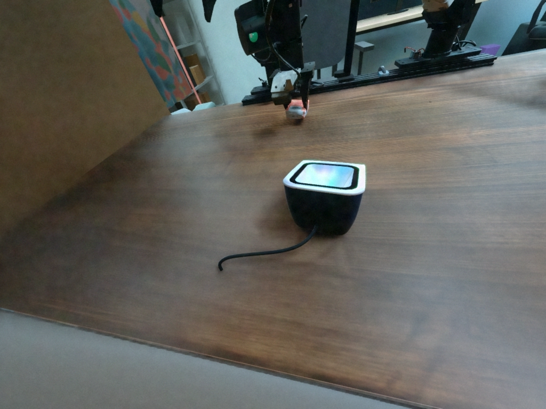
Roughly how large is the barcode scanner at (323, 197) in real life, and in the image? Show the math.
Physical size ≈ 8.1 cm
Opposite edges: (285, 194), (361, 200)
Size in pixels = √((361 − 285)² + (200 − 194)²) = 76 px
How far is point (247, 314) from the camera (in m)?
0.191
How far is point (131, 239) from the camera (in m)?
0.304
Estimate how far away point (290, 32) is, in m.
0.340
